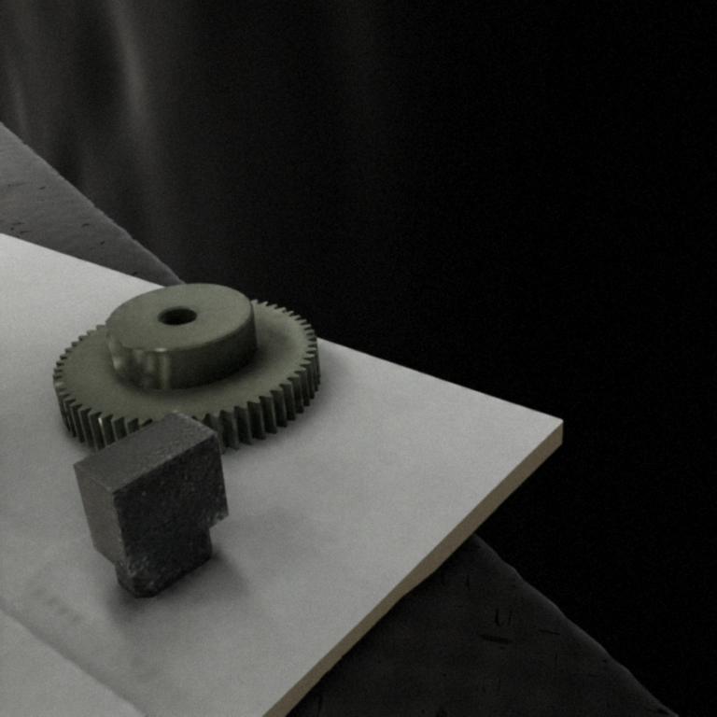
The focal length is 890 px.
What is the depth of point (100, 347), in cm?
21.7
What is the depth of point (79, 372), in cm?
20.7
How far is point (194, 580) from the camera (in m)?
0.158
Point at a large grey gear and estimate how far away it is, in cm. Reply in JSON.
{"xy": [228, 362], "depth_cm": 20.0}
